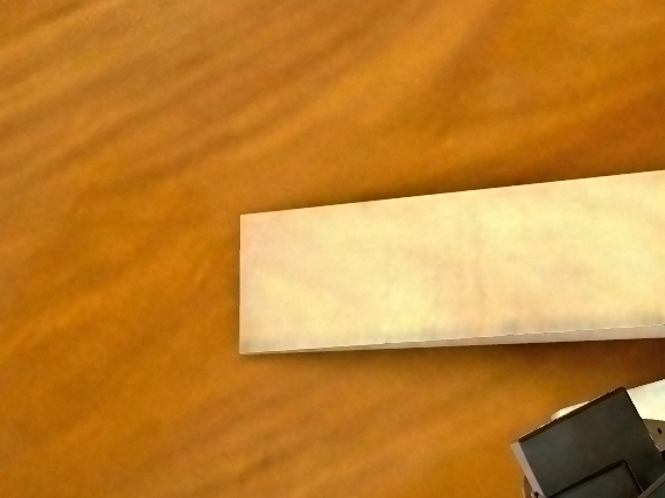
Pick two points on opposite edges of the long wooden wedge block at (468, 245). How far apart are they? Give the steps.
Physical span ~ 3.0 cm
Edge pixels: (463, 191), (479, 345)
Span in pixels = sqrt((479 - 463)**2 + (345 - 191)**2) = 155 px
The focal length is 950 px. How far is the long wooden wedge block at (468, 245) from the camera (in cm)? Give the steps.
Depth = focal length * physical span / span in pixels = 950 * 3.0 / 155 = 18.4 cm
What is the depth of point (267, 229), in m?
0.20
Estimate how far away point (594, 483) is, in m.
0.09
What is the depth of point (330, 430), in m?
0.19
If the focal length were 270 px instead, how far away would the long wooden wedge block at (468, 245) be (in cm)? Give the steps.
Depth = focal length * physical span / span in pixels = 270 * 3.0 / 155 = 5.2 cm
